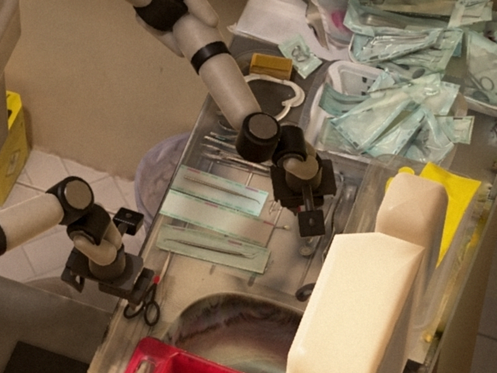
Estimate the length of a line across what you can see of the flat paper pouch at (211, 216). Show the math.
Real size ≈ 18.4 cm
Endpoints: (164, 201), (269, 235)
Size in the image = √((269 - 164)² + (235 - 201)²) = 110 px
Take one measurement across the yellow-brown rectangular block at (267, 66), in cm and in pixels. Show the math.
Real size ≈ 7.0 cm
Endpoints: (250, 64), (291, 70)
Size in the image = √((291 - 250)² + (70 - 64)²) = 41 px
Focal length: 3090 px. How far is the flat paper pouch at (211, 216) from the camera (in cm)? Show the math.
Depth = focal length · real size / size in the image = 3090 · 18.4 / 110 = 516.9 cm
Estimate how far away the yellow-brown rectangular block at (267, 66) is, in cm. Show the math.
Depth = focal length · real size / size in the image = 3090 · 7.0 / 41 = 527.6 cm
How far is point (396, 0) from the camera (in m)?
5.210
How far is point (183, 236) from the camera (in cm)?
508.2
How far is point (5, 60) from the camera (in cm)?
486.3
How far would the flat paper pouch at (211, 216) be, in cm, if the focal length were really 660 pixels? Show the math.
Depth = focal length · real size / size in the image = 660 · 18.4 / 110 = 110.4 cm
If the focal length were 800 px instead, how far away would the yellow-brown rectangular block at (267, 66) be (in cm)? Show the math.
Depth = focal length · real size / size in the image = 800 · 7.0 / 41 = 136.6 cm
